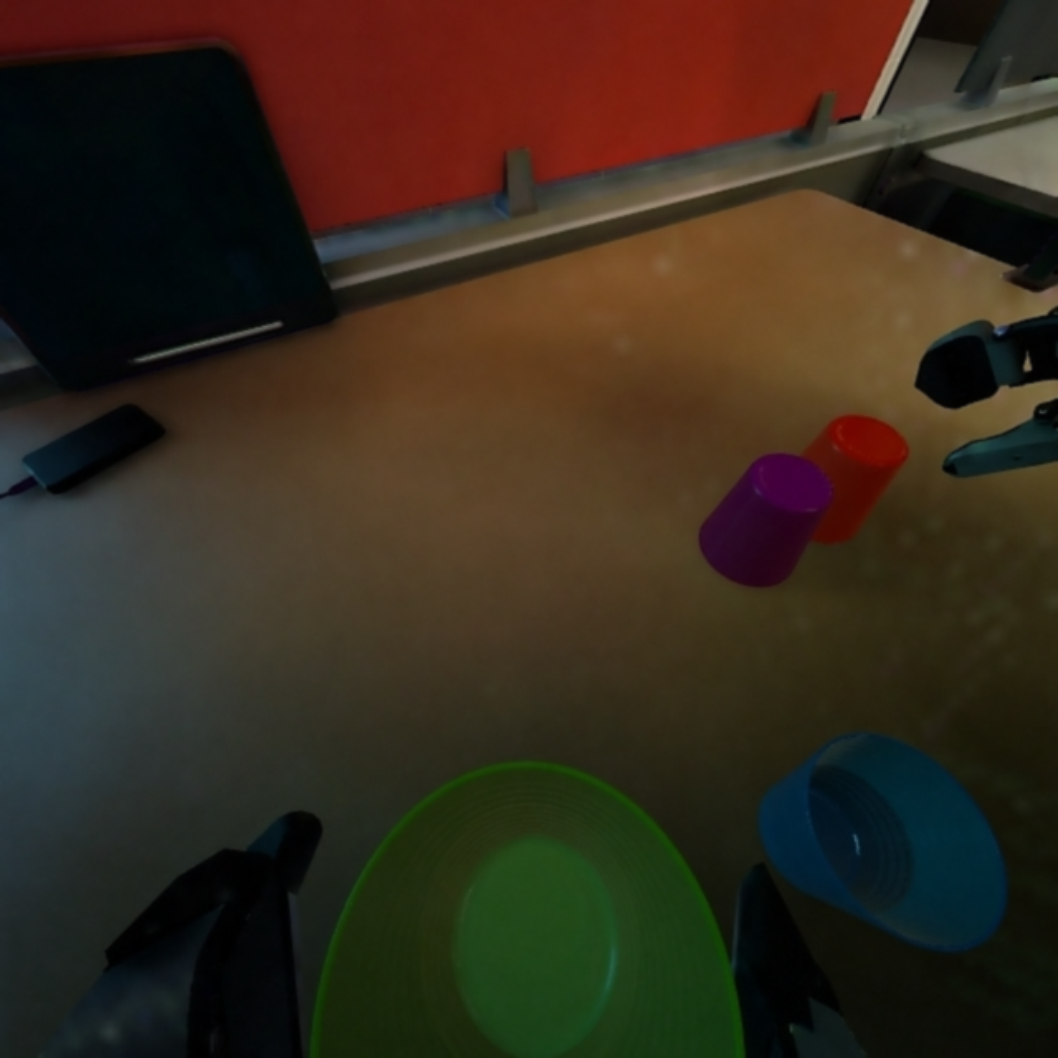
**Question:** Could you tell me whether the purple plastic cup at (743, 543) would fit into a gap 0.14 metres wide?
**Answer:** Yes.

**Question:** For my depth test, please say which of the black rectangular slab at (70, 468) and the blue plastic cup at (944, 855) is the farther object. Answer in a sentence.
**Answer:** The black rectangular slab is the more distant one.

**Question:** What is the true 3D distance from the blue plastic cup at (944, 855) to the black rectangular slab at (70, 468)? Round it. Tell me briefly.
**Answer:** Somewhere around 0.68 metres.

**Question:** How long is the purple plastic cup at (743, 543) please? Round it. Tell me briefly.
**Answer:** About 0.10 metres, I think.

